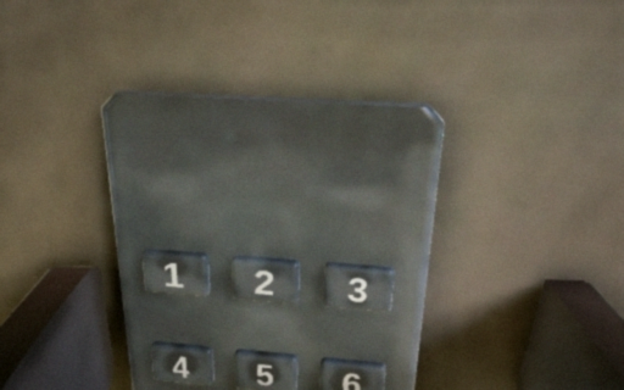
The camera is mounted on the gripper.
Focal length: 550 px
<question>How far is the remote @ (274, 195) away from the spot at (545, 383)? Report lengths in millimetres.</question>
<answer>47 mm</answer>
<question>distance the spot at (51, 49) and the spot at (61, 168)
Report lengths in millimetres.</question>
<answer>About 17 mm apart.</answer>
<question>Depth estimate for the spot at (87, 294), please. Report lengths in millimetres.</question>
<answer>It's 80 mm away.</answer>
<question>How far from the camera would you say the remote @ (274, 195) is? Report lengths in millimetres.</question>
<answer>It's about 71 mm away.</answer>
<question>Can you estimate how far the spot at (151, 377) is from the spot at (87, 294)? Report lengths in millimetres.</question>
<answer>They're about 16 mm apart.</answer>
